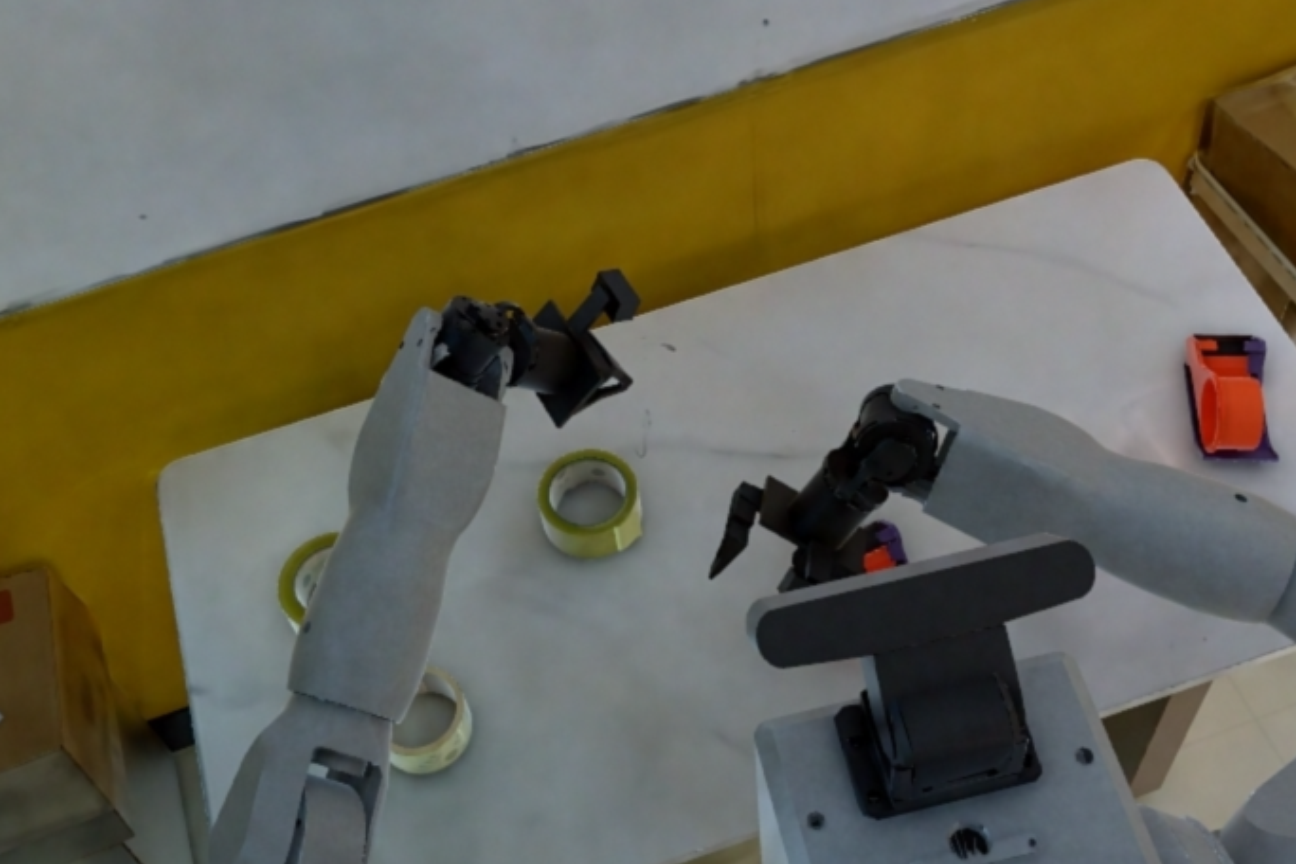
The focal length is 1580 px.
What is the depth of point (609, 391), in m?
1.490
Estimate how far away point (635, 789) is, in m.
1.456
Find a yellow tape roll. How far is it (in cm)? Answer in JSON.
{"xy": [611, 467], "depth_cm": 161.4}
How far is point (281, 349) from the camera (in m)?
1.750
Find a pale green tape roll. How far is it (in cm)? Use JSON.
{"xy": [423, 764], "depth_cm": 146.6}
